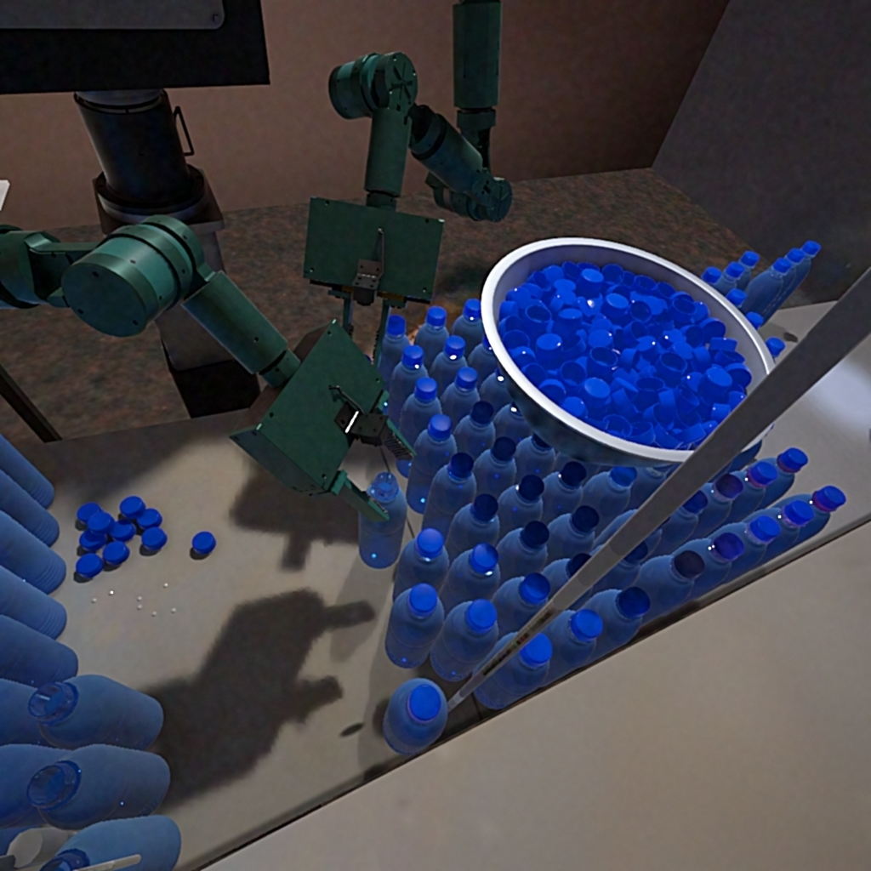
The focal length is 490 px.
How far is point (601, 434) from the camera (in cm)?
44.3
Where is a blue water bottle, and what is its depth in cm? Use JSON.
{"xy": [75, 802], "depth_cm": 37.3}
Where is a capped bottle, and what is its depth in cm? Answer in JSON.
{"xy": [407, 635], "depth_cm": 49.5}
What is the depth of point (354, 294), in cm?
53.7
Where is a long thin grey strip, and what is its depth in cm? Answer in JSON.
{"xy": [736, 435], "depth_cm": 12.3}
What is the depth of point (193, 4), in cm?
49.0
